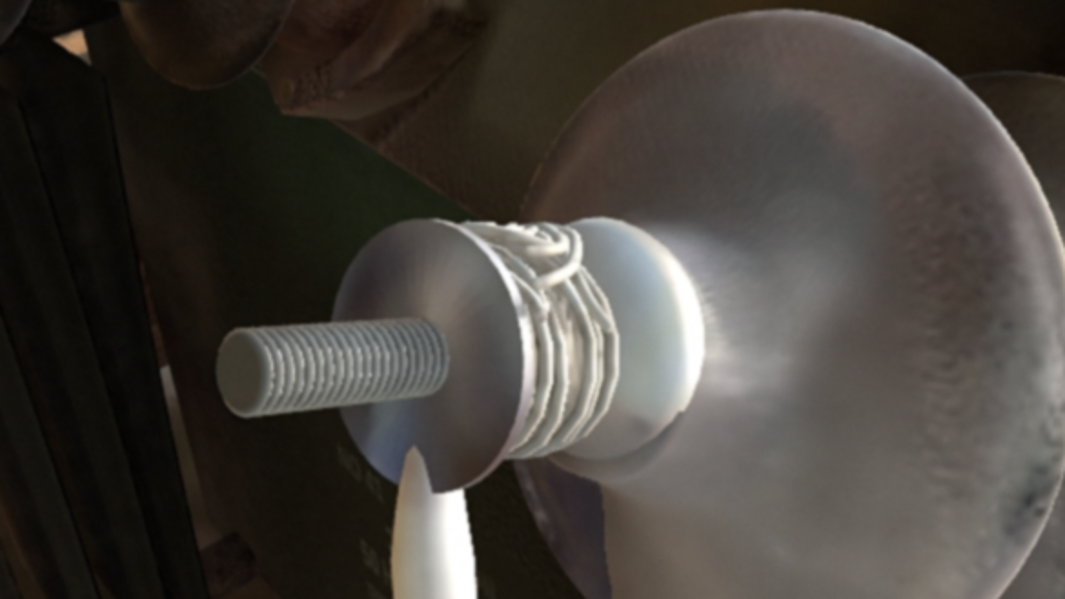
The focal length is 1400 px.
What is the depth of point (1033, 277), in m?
0.233
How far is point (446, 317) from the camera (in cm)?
20.8
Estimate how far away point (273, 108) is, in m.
0.883
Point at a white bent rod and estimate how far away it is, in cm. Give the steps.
Position in the image: (448, 554)
Edges: (391, 576), (474, 571)
Apparent size = sqrt((474 - 391)^2 + (576 - 571)^2) = 83 px
Real size ≈ 1.3 cm
Distance from the camera = focal length * real size / apparent size = 1400 * 1.3 / 83 = 21.9 cm
